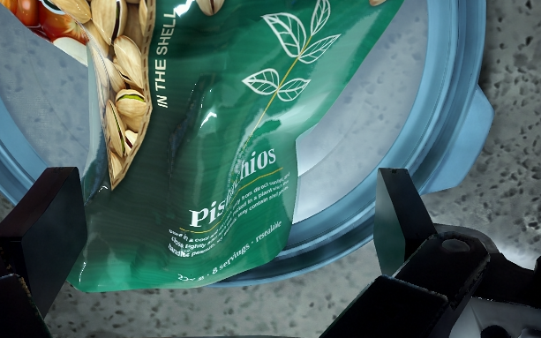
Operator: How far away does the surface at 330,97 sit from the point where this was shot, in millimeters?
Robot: Approximately 240 mm
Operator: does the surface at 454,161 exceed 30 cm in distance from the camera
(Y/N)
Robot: N
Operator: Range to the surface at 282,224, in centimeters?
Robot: Approximately 26.5 cm
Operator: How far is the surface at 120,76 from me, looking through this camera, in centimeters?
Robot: Approximately 20.1 cm
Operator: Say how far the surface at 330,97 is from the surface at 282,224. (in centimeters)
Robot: Approximately 6.2 cm
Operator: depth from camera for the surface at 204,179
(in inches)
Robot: Approximately 7.9 in
